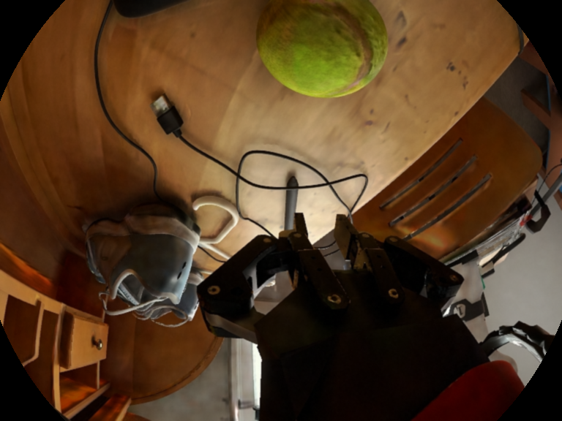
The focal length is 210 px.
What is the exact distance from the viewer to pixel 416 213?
312 mm

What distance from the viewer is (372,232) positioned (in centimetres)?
36.8

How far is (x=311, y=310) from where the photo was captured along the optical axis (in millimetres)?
72

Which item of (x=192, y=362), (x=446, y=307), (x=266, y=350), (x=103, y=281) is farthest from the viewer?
(x=192, y=362)

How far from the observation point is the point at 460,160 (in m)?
0.247

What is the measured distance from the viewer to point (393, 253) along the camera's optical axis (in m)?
0.115

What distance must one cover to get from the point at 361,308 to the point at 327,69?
0.307 feet

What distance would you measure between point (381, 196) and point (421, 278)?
0.298m

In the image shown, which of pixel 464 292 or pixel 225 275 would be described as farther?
pixel 464 292

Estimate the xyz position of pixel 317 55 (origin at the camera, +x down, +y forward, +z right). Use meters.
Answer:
(-0.057, 0.060, 0.014)

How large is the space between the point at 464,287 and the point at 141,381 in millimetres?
830

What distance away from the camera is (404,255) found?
108 millimetres

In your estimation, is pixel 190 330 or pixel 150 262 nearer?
pixel 150 262

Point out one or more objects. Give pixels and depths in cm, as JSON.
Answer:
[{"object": "black usb cable", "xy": [162, 112], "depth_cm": 12.3}, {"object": "small drawer", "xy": [90, 349], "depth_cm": 18.6}, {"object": "green tennis ball", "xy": [328, 62], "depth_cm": 6.2}, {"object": "white hanger", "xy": [208, 200], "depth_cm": 20.7}]

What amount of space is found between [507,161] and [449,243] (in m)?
0.168

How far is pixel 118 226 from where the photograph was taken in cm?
20.7

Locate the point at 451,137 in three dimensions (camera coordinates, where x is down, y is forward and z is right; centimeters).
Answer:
(-12.6, 25.9, 29.4)

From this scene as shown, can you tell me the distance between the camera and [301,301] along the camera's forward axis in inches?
3.05
